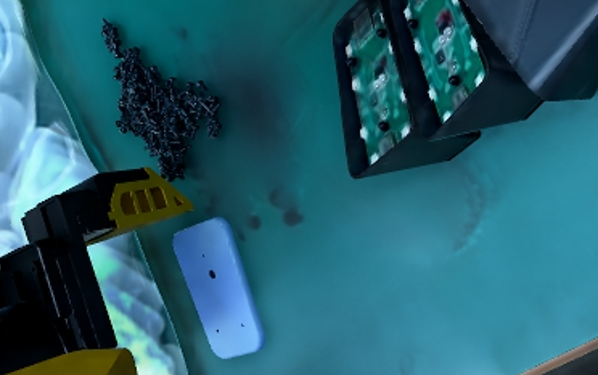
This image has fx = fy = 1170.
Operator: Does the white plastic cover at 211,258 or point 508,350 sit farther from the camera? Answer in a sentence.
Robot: Looking at the white plastic cover at 211,258 and point 508,350, the one further back is the white plastic cover at 211,258.
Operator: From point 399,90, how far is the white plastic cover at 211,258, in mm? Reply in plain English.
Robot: Straight-line distance, point 399,90 to the white plastic cover at 211,258: 192 mm.
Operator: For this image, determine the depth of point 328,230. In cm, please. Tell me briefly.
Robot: The camera sees point 328,230 at a depth of 53.1 cm.
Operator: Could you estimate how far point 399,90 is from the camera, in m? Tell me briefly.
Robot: The range from the camera to point 399,90 is 0.438 m.
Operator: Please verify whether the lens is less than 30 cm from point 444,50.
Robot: no
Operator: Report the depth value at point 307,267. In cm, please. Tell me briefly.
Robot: Point 307,267 has a depth from the camera of 54.8 cm.
